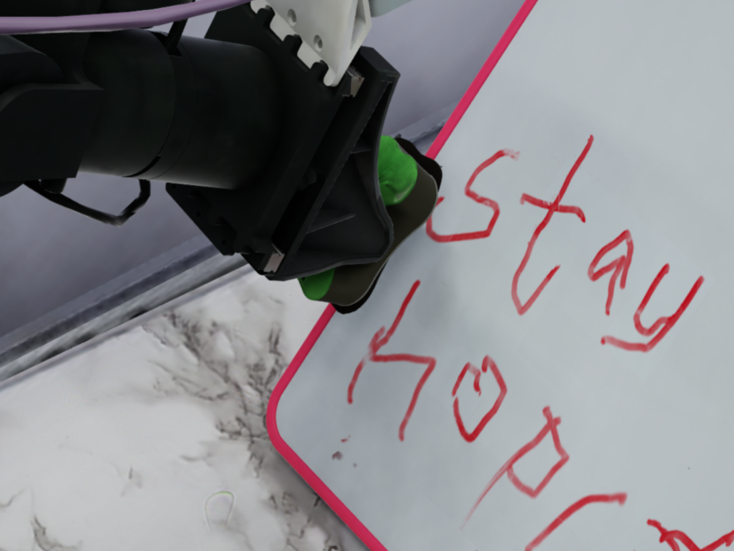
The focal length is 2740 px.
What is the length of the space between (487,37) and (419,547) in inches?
15.11

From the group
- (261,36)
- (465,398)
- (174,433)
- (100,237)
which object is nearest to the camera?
(261,36)

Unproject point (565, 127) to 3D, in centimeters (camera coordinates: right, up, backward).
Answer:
(8.4, 6.3, -116.2)

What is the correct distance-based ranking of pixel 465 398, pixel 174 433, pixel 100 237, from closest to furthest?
pixel 465 398 < pixel 174 433 < pixel 100 237

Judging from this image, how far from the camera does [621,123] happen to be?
44.99 inches

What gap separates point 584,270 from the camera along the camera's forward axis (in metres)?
1.138

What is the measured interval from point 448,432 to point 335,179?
0.143m

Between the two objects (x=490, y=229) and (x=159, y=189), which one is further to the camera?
(x=159, y=189)

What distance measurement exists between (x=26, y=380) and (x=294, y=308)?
13.4cm

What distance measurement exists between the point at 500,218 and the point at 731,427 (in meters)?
0.157

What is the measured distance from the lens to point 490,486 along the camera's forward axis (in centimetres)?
114.4

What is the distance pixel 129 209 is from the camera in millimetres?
1067

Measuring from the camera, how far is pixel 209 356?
1.303 meters

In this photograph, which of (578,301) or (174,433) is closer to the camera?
(578,301)

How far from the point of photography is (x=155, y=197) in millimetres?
1378

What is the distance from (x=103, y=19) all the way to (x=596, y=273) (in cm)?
32.4

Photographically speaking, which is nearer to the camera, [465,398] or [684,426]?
[684,426]

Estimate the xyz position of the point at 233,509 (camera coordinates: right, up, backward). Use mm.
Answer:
(-60, -105, -1230)

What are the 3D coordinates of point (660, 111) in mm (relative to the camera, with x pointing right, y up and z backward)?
(121, 68, -1131)

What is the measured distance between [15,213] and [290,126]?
0.307 meters

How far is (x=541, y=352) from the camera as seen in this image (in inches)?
44.97

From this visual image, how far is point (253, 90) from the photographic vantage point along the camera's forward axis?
105.0 centimetres

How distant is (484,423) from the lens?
1154 millimetres
